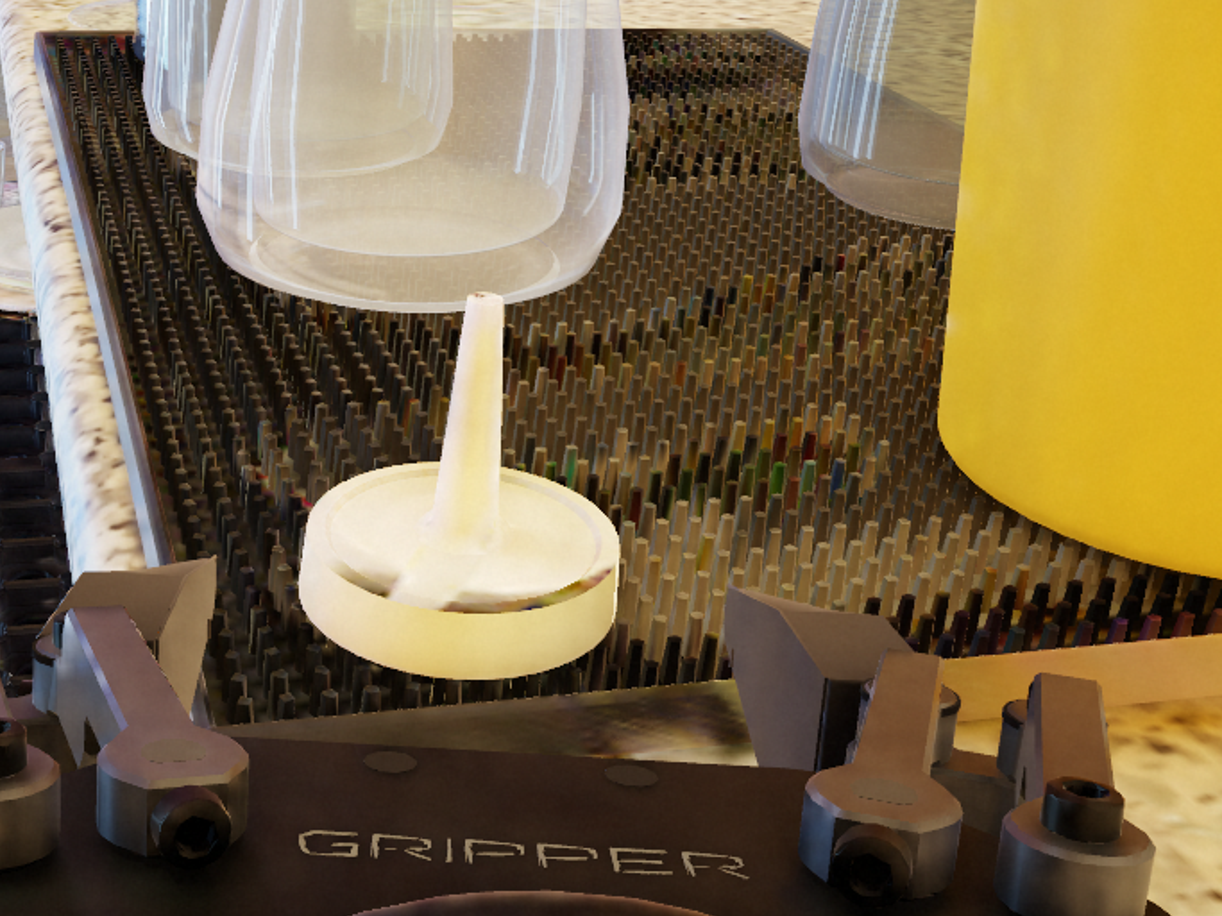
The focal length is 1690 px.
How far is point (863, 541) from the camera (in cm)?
30.8
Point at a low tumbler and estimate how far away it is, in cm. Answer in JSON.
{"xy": [441, 145], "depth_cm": 35.7}
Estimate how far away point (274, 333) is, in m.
0.385
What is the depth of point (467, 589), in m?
0.257
